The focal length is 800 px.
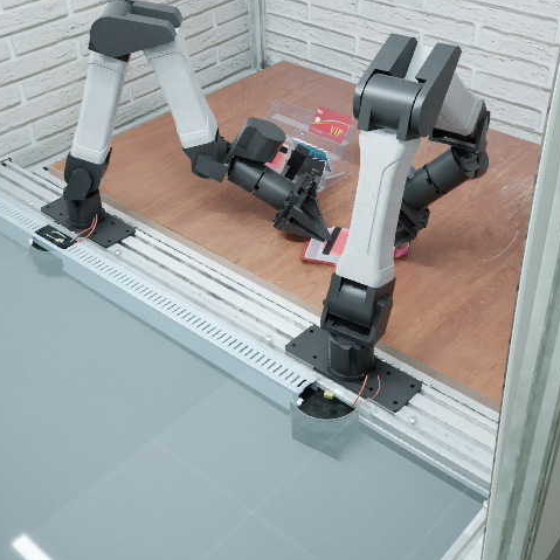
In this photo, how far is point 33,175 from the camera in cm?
160.5

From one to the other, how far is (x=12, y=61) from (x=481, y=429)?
3.742ft

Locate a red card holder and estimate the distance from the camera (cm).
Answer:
[306, 251], 134.2 cm

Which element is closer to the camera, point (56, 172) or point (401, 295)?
point (401, 295)

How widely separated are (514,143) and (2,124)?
104.2 cm

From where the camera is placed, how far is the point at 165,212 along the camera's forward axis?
1480 mm

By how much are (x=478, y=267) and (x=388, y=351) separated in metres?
0.25

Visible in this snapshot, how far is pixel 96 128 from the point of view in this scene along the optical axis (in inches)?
52.05

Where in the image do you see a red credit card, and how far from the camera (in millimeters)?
(323, 121), 1550 millimeters

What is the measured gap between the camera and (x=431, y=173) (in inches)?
47.56

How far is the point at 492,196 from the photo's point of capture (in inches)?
58.18

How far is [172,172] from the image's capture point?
5.243 ft

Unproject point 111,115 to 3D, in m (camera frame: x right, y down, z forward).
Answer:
(-0.273, -0.268, 1.309)

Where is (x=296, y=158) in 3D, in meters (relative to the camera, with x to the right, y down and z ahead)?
(0.029, -0.216, 1.422)

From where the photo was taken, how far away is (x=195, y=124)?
1304 millimetres

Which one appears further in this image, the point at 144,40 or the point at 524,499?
the point at 144,40

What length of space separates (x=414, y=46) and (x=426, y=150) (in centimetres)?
64.1

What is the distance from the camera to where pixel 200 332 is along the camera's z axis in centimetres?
119.3

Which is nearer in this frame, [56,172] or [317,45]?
[56,172]
